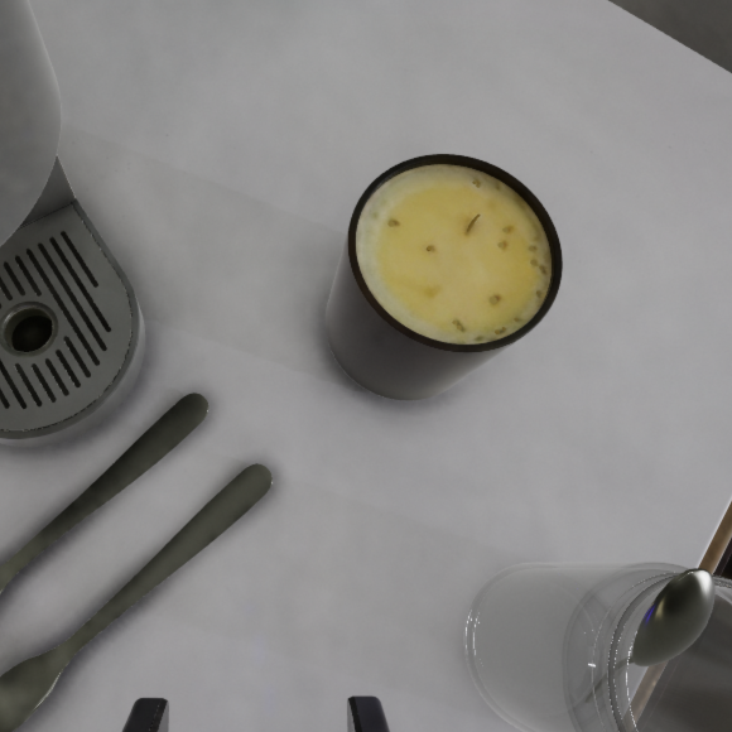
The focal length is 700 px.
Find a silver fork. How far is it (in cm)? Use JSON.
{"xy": [22, 692], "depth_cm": 29.7}
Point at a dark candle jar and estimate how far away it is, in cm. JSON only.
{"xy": [417, 327], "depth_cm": 27.8}
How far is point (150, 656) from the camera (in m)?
0.320
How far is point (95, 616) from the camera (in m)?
0.316
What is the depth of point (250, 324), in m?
0.376
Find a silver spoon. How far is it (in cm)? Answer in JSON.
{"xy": [685, 612], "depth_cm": 20.3}
